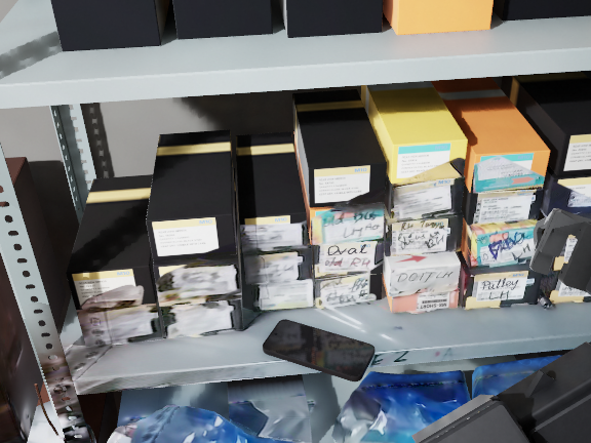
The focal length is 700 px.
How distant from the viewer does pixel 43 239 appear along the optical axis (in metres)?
1.245

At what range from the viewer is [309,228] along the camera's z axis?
105.4cm

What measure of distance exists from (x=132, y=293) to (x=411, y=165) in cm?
44.0

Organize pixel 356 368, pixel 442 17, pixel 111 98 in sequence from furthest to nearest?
pixel 356 368 → pixel 442 17 → pixel 111 98

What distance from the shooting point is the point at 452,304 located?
43.23 inches

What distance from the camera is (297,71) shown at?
770mm

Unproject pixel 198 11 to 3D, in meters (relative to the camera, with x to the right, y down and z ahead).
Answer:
(-0.115, -0.248, 0.831)

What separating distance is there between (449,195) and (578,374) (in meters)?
0.473

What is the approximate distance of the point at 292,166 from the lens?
3.702 feet

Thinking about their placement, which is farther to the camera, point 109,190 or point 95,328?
point 109,190

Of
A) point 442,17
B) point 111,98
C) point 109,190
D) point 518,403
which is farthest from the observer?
point 109,190

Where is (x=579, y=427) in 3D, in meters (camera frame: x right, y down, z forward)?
(0.229, 0.166, 0.562)

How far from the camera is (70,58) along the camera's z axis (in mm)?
806

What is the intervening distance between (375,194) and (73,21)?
466 mm

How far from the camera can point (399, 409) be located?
1275 mm

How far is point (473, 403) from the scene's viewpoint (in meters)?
0.602

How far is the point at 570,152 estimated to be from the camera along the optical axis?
0.992 m

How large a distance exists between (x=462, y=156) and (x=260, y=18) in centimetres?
34.9

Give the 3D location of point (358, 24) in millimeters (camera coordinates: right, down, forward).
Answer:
(76, -237, 838)

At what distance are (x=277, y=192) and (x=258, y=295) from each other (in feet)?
0.541

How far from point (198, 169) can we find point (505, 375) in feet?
2.306

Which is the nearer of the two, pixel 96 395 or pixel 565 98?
pixel 565 98

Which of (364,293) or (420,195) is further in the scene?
(364,293)
